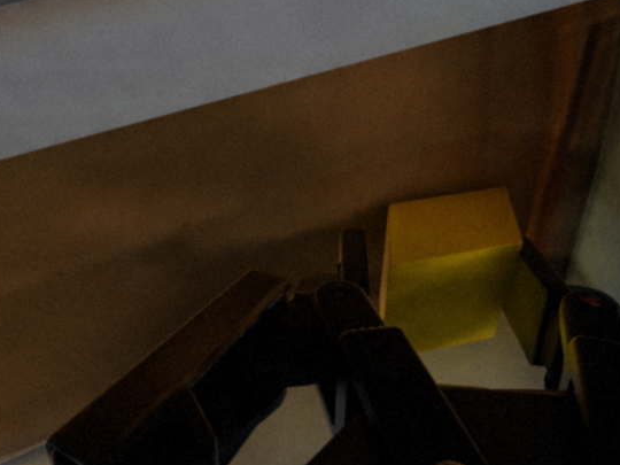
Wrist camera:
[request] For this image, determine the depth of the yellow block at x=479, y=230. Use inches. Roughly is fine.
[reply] ~6in
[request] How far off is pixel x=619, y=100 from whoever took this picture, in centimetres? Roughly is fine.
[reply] ~15cm
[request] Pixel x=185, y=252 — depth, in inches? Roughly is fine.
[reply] ~6in
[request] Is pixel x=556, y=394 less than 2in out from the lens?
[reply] No
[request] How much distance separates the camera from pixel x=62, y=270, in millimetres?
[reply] ~147mm
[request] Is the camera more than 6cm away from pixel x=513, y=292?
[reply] Yes
